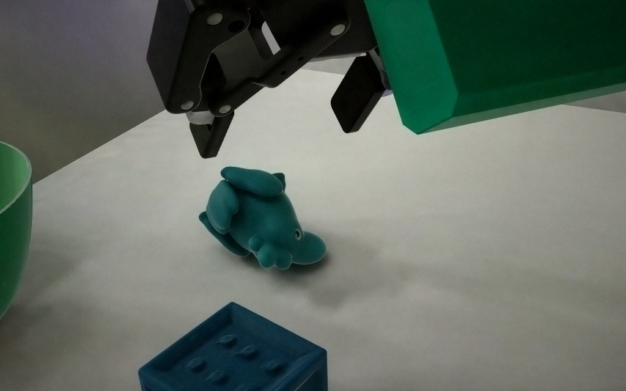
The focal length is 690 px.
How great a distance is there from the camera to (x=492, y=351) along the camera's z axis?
0.348 m

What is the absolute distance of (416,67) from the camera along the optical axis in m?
0.155

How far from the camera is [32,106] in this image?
0.985 meters

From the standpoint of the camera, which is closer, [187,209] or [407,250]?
[407,250]

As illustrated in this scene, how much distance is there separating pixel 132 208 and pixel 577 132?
1.214 ft

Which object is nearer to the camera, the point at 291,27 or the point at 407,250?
the point at 291,27

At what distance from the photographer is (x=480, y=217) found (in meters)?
0.463

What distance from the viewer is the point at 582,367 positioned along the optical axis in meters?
0.336

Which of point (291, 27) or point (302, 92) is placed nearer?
point (291, 27)

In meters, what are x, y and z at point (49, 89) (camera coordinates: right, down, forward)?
(-0.366, -0.147, 0.952)

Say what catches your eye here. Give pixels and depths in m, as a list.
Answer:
- teal toy (242, 205): 0.407 m

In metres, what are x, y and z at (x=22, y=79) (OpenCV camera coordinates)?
(-0.410, -0.164, 0.968)

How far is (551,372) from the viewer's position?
0.334m

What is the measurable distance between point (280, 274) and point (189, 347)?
0.138 metres

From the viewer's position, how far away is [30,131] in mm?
1012

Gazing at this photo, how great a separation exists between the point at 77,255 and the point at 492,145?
0.333 m

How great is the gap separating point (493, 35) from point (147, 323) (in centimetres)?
27.8

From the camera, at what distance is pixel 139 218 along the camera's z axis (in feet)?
1.557
